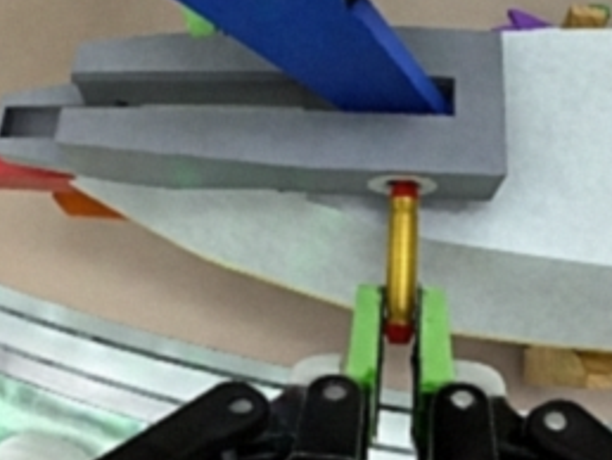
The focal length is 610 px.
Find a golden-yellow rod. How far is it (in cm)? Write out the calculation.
Location: (406, 190)
Opposite edges: (398, 343), (405, 180)
Apparent span = √((405 - 398)² + (343 - 180)²) = 163 px
True span ≈ 4.4 cm
Depth = focal length · true span / apparent span = 610 · 4.4 / 163 = 16.5 cm
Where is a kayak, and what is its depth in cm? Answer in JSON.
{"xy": [579, 200], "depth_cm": 18.0}
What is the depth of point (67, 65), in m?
0.349
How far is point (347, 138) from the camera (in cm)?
16.0
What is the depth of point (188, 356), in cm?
43.8
